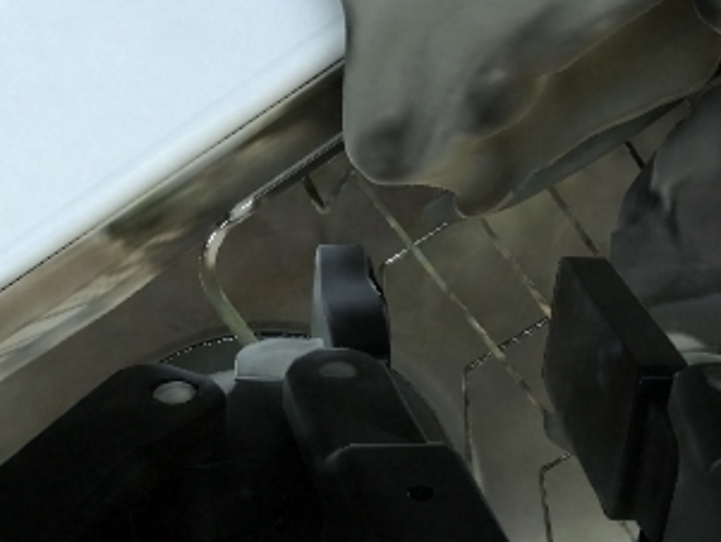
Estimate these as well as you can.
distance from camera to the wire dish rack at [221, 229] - 27.9 cm
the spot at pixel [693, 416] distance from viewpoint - 12.2 cm
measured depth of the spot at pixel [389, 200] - 48.0 cm
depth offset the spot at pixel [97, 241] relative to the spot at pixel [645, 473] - 13.1 cm
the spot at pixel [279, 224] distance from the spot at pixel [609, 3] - 25.1 cm
